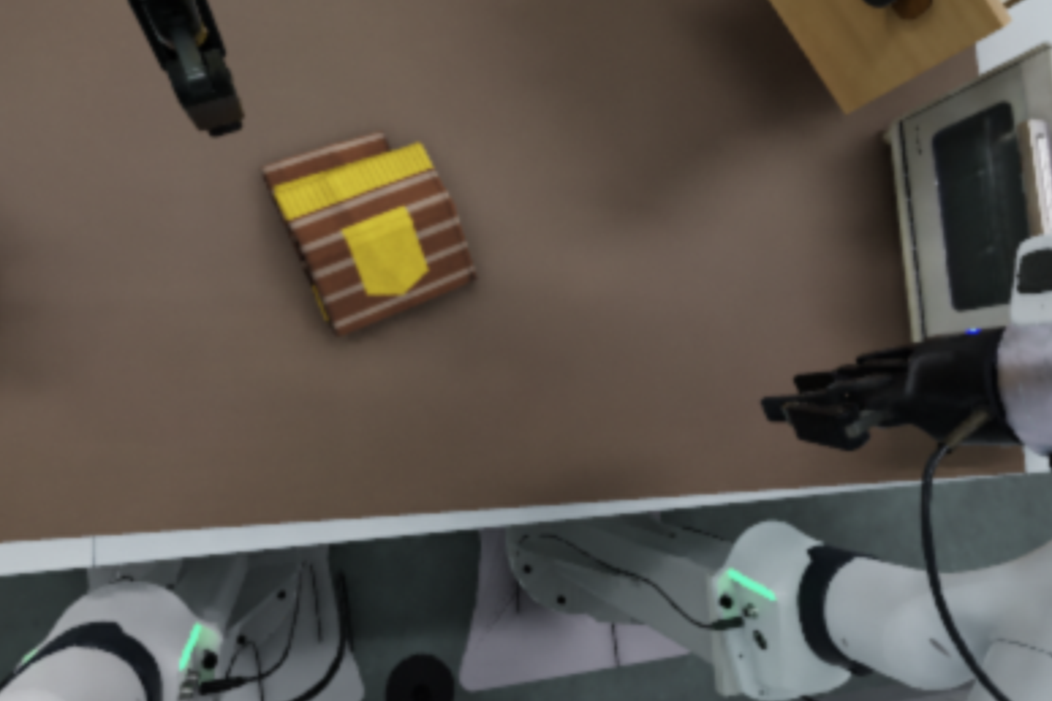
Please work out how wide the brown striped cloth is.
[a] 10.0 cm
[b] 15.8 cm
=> [b]
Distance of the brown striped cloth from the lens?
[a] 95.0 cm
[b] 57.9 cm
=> [b]
